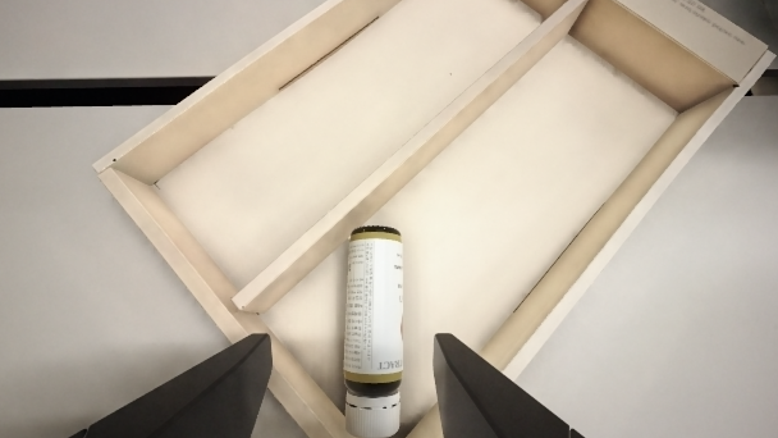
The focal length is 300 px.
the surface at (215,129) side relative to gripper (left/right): left
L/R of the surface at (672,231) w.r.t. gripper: right
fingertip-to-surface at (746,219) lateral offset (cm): right: 20.2
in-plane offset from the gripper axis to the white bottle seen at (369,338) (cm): right: 0.3 and down: 2.0
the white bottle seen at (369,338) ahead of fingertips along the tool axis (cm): 3.5
